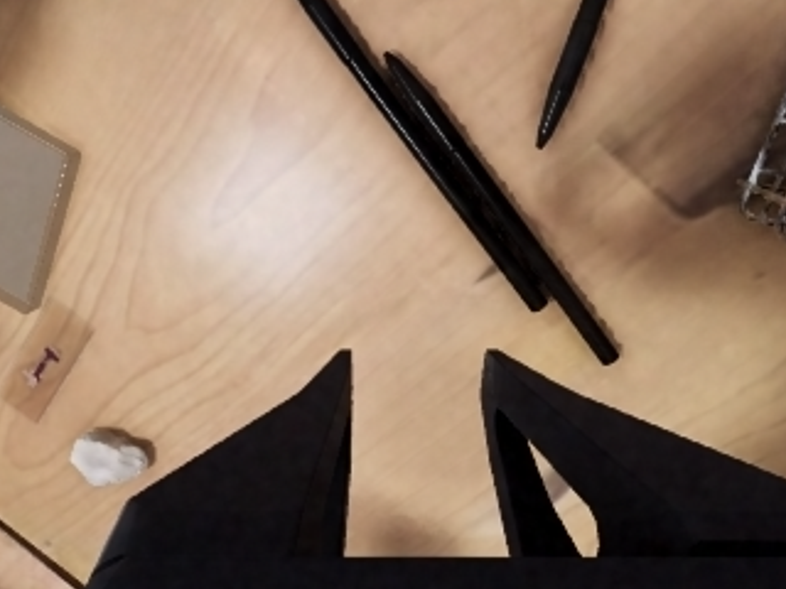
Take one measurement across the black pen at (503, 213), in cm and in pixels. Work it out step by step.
True span ≈ 14.2 cm
Edge pixels: (385, 51), (613, 363)
Apparent span = √((613 - 385)² + (363 - 51)²) = 386 px
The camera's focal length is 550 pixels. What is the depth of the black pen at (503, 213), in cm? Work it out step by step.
Depth = focal length · true span / apparent span = 550 · 14.2 / 386 = 20.2 cm
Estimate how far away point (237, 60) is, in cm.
20.5
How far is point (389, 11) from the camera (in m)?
0.189
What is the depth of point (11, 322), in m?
0.272
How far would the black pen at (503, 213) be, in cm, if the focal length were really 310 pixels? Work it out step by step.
Depth = focal length · true span / apparent span = 310 · 14.2 / 386 = 11.4 cm
